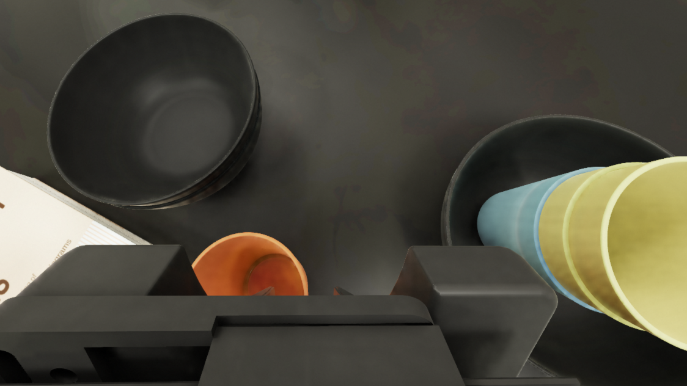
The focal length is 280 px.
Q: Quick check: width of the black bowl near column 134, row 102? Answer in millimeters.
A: Roughly 173 mm.
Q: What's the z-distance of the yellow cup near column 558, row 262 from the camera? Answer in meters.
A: It's 0.14 m away.
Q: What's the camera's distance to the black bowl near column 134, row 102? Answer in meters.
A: About 0.28 m.
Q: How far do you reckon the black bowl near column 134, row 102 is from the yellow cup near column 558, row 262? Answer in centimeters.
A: Looks like 35 cm.
